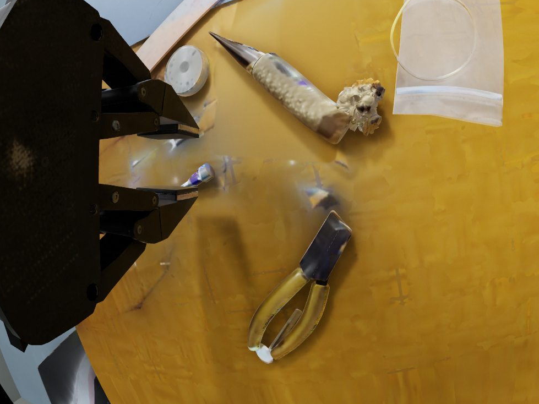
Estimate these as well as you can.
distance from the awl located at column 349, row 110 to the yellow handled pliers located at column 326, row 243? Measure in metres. 0.076 metres
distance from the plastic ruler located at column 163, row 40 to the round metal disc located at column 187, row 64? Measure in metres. 0.034 metres
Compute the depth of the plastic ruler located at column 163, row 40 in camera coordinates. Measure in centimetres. 19.8 centimetres
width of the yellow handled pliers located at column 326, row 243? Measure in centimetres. 3.1 centimetres
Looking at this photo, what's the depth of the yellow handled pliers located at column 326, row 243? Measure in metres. 0.185 metres
